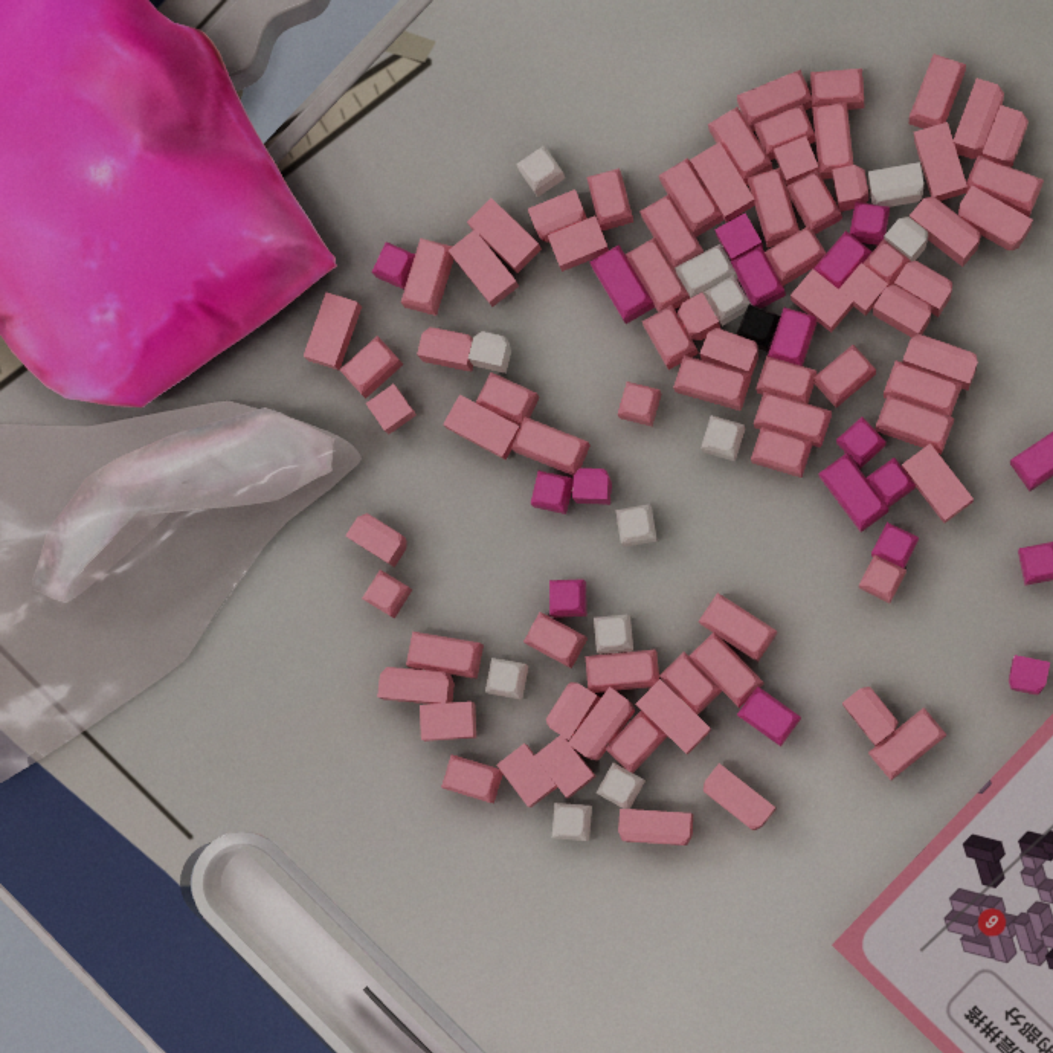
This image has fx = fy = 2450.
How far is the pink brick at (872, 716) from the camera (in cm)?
54.4
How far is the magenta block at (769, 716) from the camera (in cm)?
59.0
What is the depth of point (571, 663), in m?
0.57
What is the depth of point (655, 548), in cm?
58.0
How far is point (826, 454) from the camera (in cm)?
57.8
